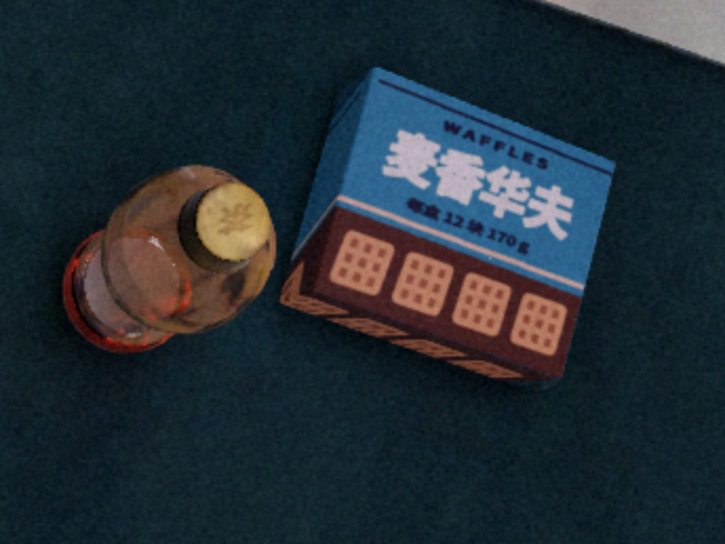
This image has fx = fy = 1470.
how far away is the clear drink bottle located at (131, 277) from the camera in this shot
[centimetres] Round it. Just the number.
63
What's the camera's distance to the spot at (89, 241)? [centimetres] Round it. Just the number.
75
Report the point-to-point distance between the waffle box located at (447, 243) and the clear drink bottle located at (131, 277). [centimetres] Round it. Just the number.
23
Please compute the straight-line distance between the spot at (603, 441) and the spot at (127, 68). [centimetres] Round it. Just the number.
36
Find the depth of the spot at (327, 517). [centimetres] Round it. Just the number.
81
